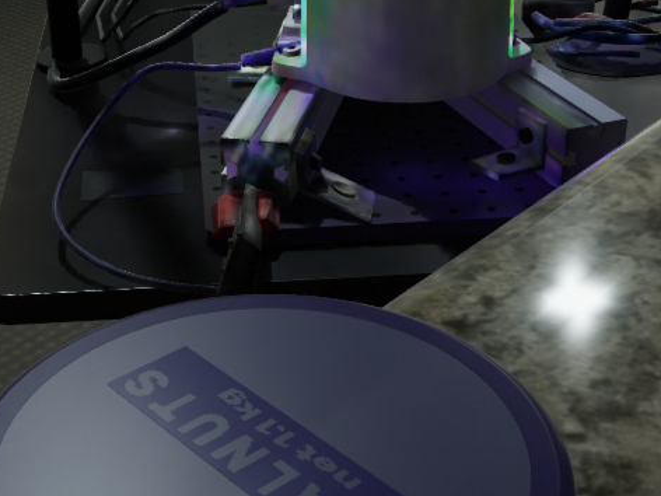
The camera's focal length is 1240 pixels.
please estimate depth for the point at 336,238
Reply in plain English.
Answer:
The camera is 80.8 centimeters from the point at 336,238.
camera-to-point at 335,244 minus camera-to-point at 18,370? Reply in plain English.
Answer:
Looks like -114.1 centimeters.
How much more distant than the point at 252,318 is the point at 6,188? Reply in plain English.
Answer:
Estimated 60.6 centimeters.
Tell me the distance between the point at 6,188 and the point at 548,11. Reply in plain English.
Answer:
Close to 53.4 centimeters.
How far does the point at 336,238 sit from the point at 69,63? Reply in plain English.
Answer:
roughly 37.7 centimeters
